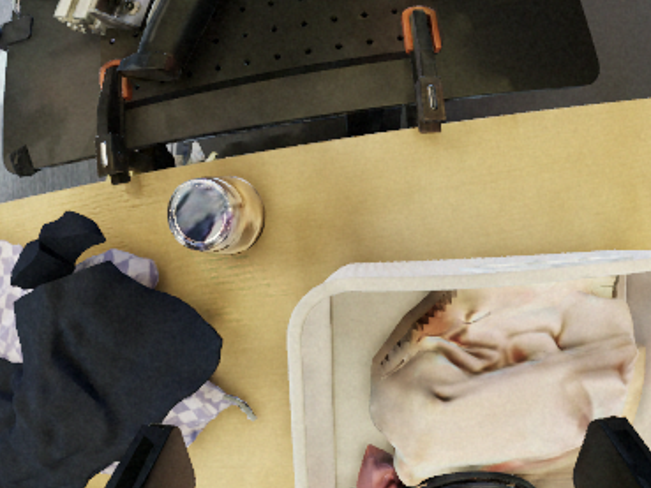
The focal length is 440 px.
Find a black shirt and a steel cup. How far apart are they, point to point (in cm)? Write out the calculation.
Black shirt: at (149, 346), depth ≈ 27.4 cm
Steel cup: at (231, 229), depth ≈ 28.0 cm
Offset across the image ≈ 10.9 cm
Depth offset = 28.0 − 27.4 = 0.6 cm
Straight-line distance = √(offset across the image² + depth offset²) = √(10.9² + 0.6²) = 10.9 cm
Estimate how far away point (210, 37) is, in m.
0.35
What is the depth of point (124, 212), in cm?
34.5
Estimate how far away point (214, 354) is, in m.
0.27
